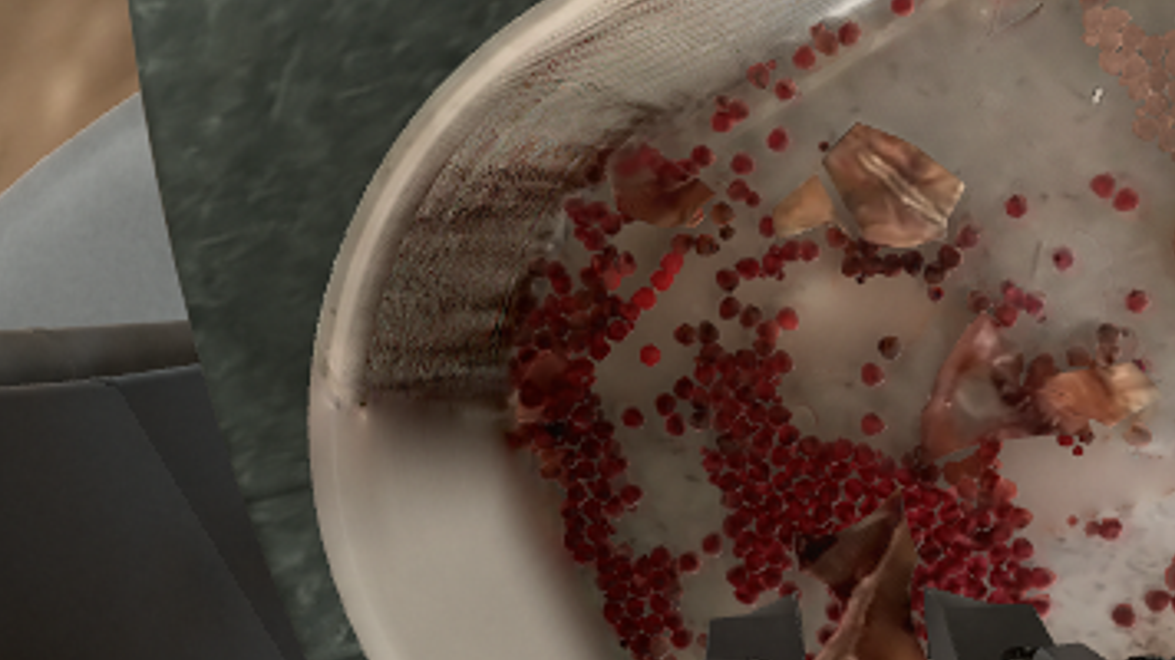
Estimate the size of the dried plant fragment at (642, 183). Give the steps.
True span ≈ 2.0 cm
Endpoints: (607, 159), (692, 217)
Span in the image = √((692 - 607)² + (217 - 159)²) = 103 px
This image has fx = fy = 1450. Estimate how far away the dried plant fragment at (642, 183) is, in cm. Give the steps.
Distance from the camera = focal length × true span / span in the image = 1450 × 2.0 / 103 = 28.2 cm
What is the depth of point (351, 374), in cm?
23.1
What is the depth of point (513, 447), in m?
0.300
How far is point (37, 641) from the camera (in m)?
0.353
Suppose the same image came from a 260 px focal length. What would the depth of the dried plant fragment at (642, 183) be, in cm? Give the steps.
Distance from the camera = focal length × true span / span in the image = 260 × 2.0 / 103 = 5.0 cm
